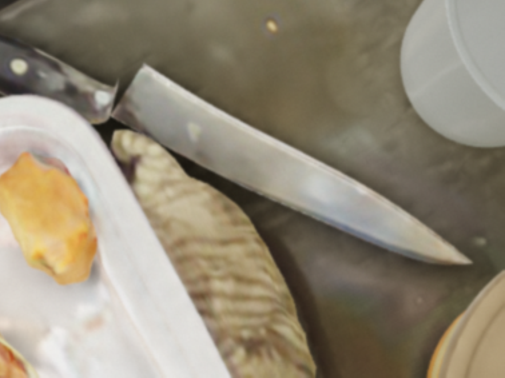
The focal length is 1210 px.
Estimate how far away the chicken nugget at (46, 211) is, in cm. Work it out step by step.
Physical size ≈ 6.2 cm
Edge pixels: (17, 156), (83, 281)
Size in the image = √((83 − 17)² + (281 − 156)²) = 141 px
Depth = focal length × physical size ÷ size in the image = 1210 × 6.2 ÷ 141 = 53.2 cm
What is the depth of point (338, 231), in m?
0.548
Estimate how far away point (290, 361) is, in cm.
51.9
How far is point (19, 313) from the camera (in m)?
0.534
